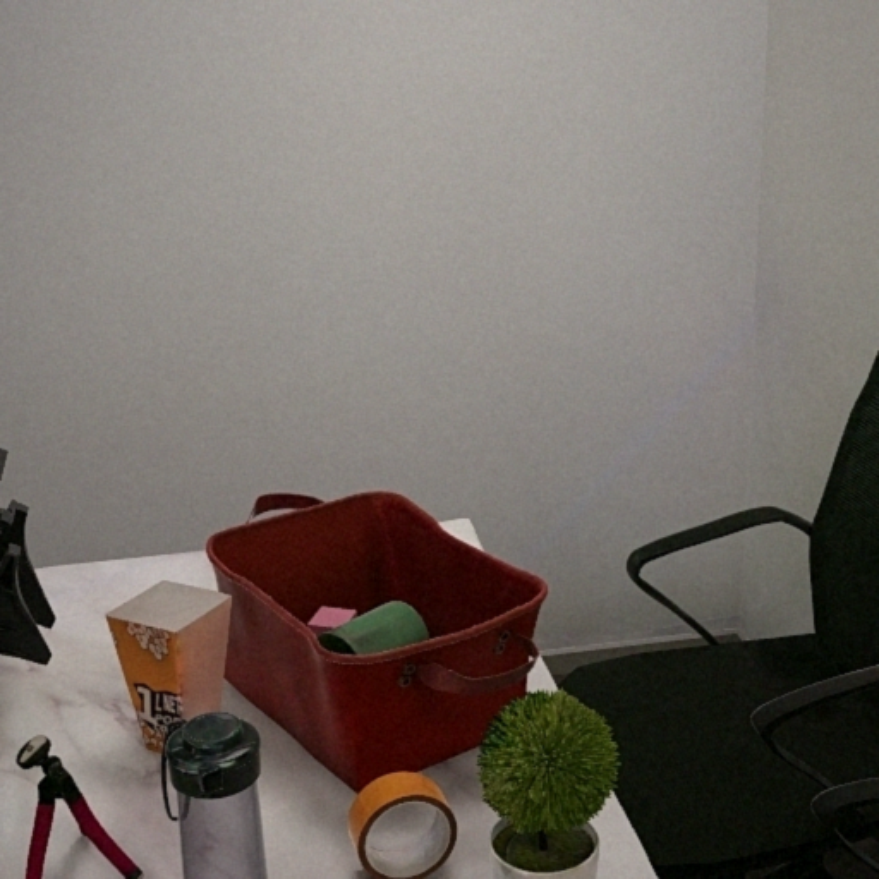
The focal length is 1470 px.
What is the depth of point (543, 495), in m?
2.990
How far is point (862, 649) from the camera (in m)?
2.152
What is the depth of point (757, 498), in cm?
300.4
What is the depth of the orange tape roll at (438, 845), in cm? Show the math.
Actual size ≈ 9.4 cm
Opposite edges: (355, 851), (448, 804)
Apparent size = sqrt((448 - 355)^2 + (851 - 804)^2) = 104 px
Depth = focal length * actual size / apparent size = 1470 * 9.4 / 104 = 132.9 cm
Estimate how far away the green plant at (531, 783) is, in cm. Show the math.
Actual size ≈ 11.0 cm
Opposite edges: (484, 783), (612, 783)
Apparent size = 612 - 484 = 128 px
Depth = focal length * actual size / apparent size = 1470 * 11.0 / 128 = 126.3 cm
